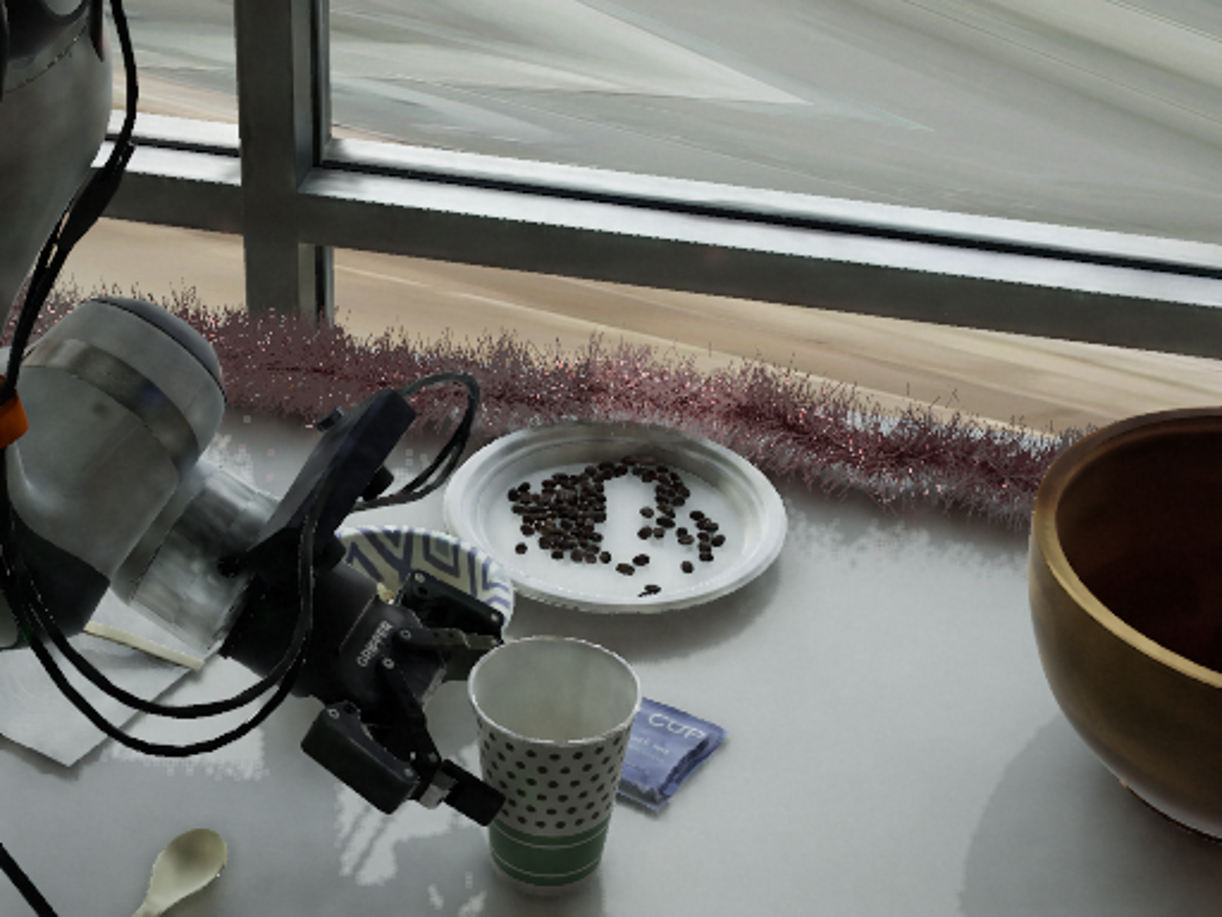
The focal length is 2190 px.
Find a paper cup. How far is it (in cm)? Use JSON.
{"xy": [535, 691], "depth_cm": 116.7}
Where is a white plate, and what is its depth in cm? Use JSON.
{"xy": [471, 512], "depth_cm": 142.5}
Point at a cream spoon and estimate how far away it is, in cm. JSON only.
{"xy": [196, 860], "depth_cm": 116.0}
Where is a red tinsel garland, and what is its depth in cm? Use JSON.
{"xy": [695, 404], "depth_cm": 150.4}
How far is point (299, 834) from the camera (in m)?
1.186
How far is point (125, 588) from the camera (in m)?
1.120
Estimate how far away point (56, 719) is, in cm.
124.9
